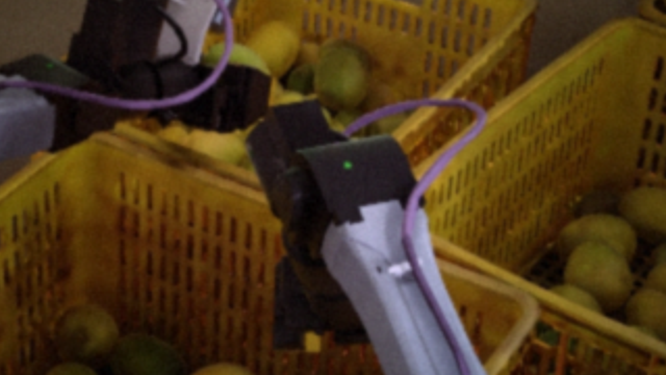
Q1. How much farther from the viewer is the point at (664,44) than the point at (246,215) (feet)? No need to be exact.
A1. 1 foot

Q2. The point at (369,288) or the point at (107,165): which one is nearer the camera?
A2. the point at (369,288)

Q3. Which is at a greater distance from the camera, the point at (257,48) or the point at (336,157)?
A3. the point at (257,48)

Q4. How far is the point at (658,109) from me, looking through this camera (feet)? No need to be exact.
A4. 7 feet

